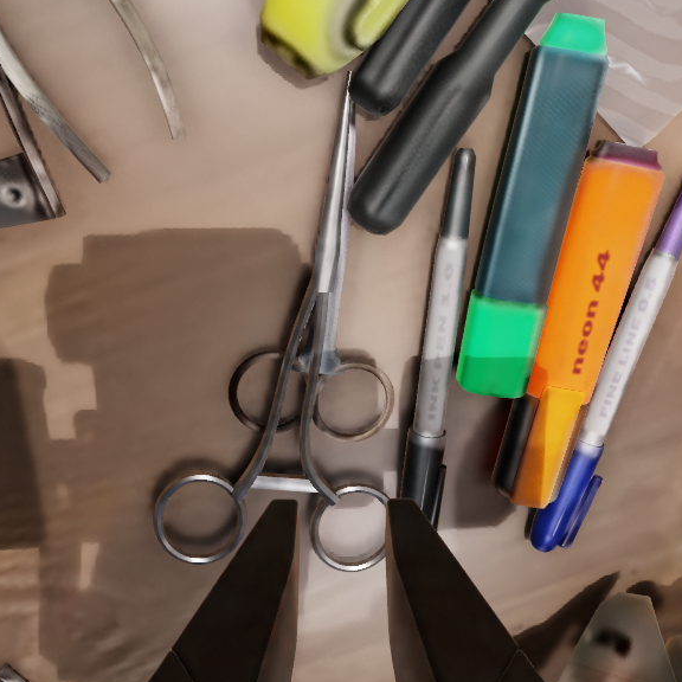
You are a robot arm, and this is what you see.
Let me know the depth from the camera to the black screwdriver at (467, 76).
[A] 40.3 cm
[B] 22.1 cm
[B] 22.1 cm
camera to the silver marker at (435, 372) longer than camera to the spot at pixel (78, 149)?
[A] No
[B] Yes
[B] Yes
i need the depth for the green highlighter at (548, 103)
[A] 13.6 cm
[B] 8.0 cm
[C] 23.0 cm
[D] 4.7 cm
[C] 23.0 cm
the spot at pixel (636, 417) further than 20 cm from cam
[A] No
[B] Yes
[B] Yes
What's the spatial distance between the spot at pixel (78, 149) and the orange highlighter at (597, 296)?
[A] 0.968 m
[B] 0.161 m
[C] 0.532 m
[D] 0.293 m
[B] 0.161 m
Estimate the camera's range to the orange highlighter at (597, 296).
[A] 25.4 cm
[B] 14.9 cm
[A] 25.4 cm
